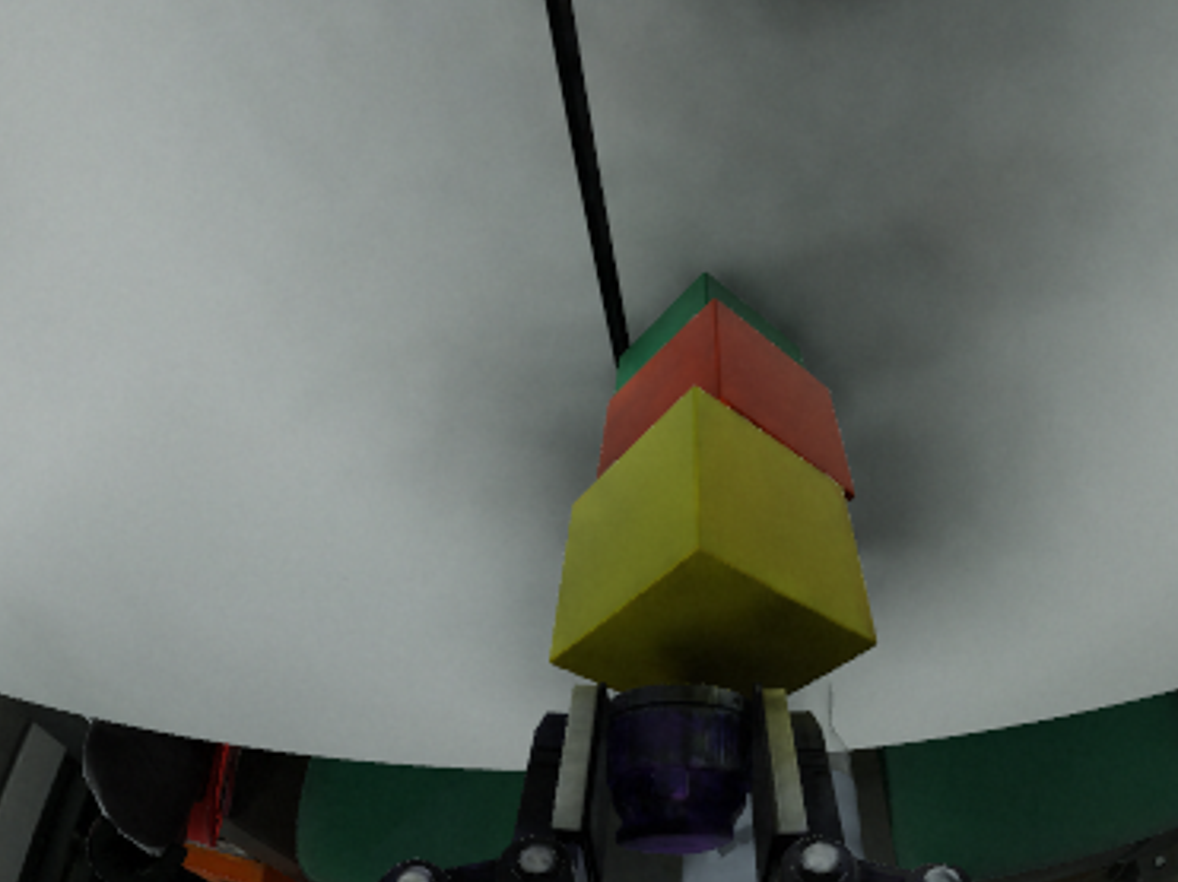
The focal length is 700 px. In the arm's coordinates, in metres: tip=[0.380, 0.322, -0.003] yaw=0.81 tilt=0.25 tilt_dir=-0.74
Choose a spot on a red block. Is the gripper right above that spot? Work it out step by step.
Red block: pixel (735, 350)
Going straight down, the gripper lands at: (680, 677)
Offset right in the image ≈ 0.014 m
Offset up in the image ≈ 0.033 m
Image right, in the arm's axes = (cos(yaw), sin(yaw)) = (cos(0.81), sin(0.81)) = (0.689, 0.724)
Image up, in the arm's axes = (-sin(yaw), cos(yaw)) = (-0.724, 0.689)
Move = offset right · image right + offset up · image up = 0.014 · (0.689, 0.724) + 0.033 · (-0.724, 0.689) = (-0.014, 0.033) m
New position = tip + move = (0.380, 0.322) + (-0.014, 0.033) = (0.366, 0.355) m
Length of the move = √((-0.014)² + 0.033²) = 0.036 m
Lined up (within 0.02 m)? 0.036 ≥ 0.02, so no
